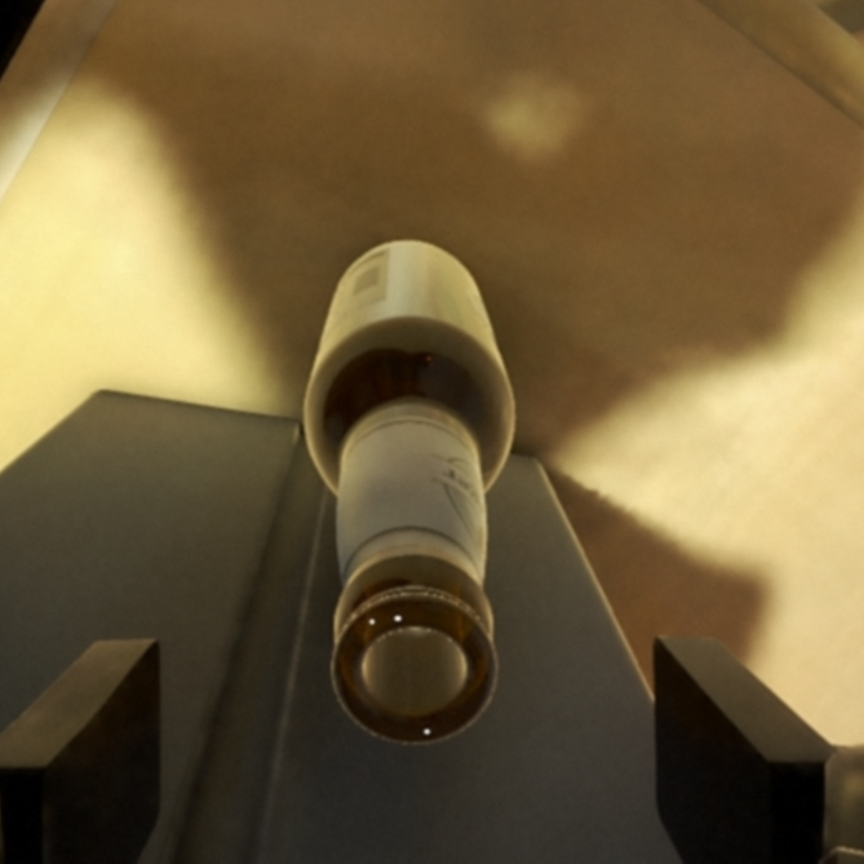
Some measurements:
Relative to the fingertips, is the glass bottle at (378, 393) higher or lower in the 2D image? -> In the 2D image, the glass bottle at (378, 393) appears higher than the fingertips.
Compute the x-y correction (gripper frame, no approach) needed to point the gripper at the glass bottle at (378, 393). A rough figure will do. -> The in-plane displacement from the gripper axis to the glass bottle at (378, 393) amounts to 0.01 meters left and 0.03 meters up.
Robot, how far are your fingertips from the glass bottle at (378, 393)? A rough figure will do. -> That's about 0.11 meters.
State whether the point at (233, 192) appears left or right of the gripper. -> From what I can see, left.
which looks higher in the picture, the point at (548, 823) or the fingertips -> In the picture, the fingertips appear higher than the point at (548, 823).
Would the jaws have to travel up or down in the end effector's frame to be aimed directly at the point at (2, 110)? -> To aim directly at the point at (2, 110), the end effector must shift, in its own frame, up.
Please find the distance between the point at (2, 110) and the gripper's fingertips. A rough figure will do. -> Roughly 0.31 meters.
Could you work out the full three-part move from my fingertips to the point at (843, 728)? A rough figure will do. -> 0.20 meters right, 0.13 meters down and 0.31 meters forward in the gripper frame.
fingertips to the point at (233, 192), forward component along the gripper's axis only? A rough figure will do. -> About 0.24 meters.
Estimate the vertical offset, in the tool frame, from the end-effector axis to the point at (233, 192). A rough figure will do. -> About 0.10 meters up.
